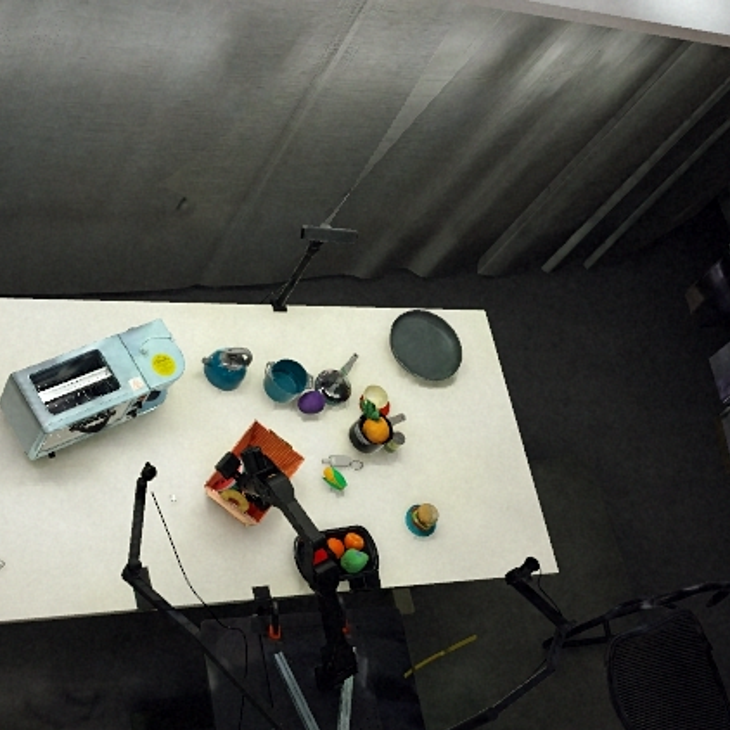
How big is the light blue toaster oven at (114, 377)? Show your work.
True span ≈ 48.0 cm
Edges: (8, 422), (179, 351)
Apparent span = sqrt((179 - 8)^2 + (422 - 351)^2) = 185 px
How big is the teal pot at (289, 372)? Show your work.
True span ≈ 14.3 cm
Edges: (263, 380), (312, 380)
Apparent span = 312 - 263 = 49 px
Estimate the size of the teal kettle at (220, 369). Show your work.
True span ≈ 12.0 cm
Edges: (204, 369), (246, 369)
Apparent span = 246 - 204 = 42 px
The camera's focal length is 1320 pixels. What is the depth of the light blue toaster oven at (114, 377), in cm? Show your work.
Depth = focal length * true span / apparent span = 1320 * 48.0 / 185 = 342.5 cm
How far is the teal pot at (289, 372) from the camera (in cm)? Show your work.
Depth = focal length * true span / apparent span = 1320 * 14.3 / 49 = 385.2 cm
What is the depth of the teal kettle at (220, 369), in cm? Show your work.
Depth = focal length * true span / apparent span = 1320 * 12.0 / 42 = 377.1 cm
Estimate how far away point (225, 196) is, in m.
4.26
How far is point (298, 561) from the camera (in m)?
3.62
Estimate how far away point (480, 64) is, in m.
4.01
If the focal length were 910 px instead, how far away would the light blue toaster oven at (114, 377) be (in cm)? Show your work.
Depth = focal length * true span / apparent span = 910 * 48.0 / 185 = 236.1 cm
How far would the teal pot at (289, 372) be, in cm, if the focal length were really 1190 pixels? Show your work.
Depth = focal length * true span / apparent span = 1190 * 14.3 / 49 = 347.3 cm
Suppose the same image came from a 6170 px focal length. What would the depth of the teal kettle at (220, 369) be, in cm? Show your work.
Depth = focal length * true span / apparent span = 6170 * 12.0 / 42 = 1762.9 cm
